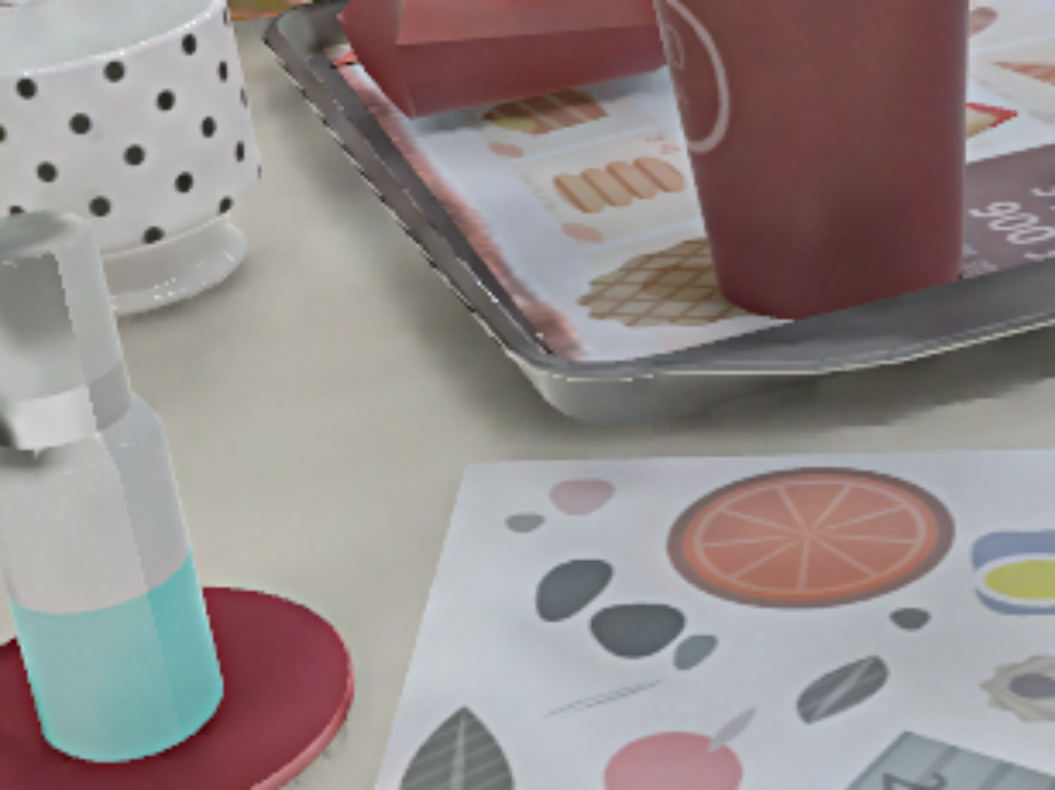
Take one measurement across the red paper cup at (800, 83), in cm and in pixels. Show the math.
Physical span: about 6.9 cm
Opposite edges: (677, 101), (968, 60)
Apparent span = sqrt((968 - 677)^2 + (101 - 60)^2) = 294 px
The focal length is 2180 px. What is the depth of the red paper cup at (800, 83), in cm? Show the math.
Depth = focal length * physical span / apparent span = 2180 * 6.9 / 294 = 51.2 cm
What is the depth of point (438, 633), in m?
0.444
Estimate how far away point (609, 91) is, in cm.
73.3
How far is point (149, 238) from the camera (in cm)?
62.0
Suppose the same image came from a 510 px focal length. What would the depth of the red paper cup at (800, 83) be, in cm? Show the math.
Depth = focal length * physical span / apparent span = 510 * 6.9 / 294 = 12.0 cm
